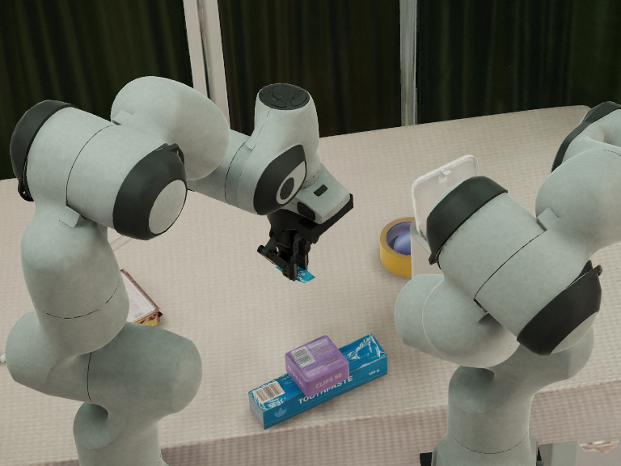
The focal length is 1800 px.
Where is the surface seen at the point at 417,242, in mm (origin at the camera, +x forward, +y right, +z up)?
(2665, 159, -14)

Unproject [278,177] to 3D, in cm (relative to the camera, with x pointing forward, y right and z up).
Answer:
(237.2, -4.2, 7.3)

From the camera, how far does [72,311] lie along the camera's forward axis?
2086 millimetres

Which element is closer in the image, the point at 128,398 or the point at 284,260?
the point at 128,398

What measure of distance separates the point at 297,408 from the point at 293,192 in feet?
1.252

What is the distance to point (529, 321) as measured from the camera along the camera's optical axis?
1939 millimetres

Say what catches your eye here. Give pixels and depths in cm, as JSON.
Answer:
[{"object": "purple box", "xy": [314, 375], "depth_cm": 259.9}, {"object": "blue long box", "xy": [283, 392], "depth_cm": 262.5}]

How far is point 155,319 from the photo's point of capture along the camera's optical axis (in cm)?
277.9

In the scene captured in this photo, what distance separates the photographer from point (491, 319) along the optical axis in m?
2.015

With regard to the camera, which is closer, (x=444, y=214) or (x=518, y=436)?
(x=444, y=214)

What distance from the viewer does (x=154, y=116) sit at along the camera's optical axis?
2071mm

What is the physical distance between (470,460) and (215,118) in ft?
2.001

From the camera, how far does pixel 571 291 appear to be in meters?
1.931

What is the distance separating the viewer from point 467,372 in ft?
7.800

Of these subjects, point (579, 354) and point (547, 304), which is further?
point (579, 354)

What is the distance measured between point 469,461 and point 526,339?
0.507 m

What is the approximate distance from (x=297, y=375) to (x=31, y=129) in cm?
72.0

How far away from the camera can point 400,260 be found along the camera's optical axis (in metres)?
2.816
